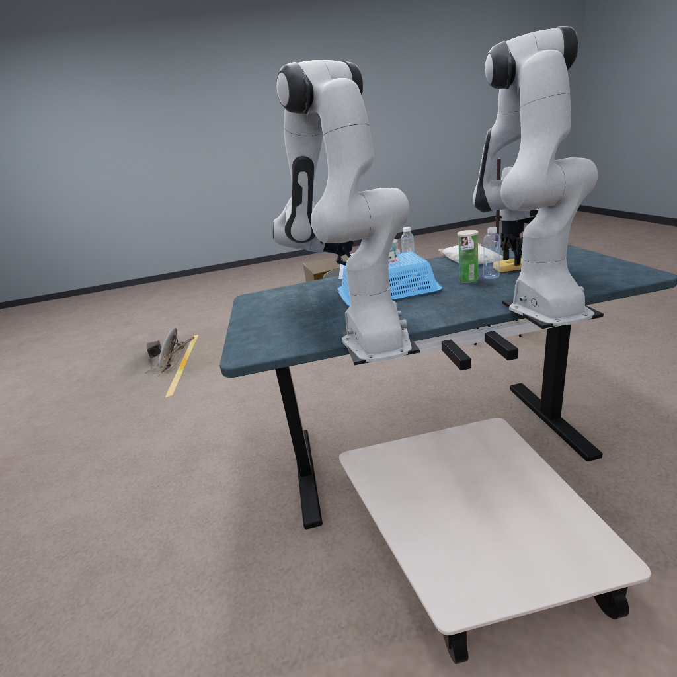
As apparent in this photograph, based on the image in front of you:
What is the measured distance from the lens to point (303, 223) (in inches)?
48.03

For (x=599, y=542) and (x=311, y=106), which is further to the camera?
(x=599, y=542)

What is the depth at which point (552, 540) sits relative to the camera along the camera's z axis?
112.6cm

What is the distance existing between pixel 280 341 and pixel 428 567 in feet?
2.468

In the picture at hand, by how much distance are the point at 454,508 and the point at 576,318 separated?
2.197 feet

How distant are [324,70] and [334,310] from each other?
2.273ft

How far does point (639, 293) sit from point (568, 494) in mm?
652

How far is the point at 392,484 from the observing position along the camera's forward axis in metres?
1.391

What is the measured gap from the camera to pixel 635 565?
1.034m

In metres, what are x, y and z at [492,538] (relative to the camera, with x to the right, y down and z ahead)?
(0.439, 0.569, 1.157)

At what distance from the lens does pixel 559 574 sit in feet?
3.415

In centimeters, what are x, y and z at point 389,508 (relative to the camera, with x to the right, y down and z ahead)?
(16.4, 54.4, 130.0)

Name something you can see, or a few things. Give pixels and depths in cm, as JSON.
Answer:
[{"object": "clear bottle", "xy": [490, 272], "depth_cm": 144.0}, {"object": "blue basket", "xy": [414, 260], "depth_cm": 145.1}, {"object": "green tall can", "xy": [469, 246], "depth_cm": 139.0}]

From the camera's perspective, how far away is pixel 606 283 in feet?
4.194

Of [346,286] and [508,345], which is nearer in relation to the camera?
[508,345]

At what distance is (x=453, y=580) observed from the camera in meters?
1.065

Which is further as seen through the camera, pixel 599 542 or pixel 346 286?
pixel 346 286

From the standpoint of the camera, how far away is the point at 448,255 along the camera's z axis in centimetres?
174.8
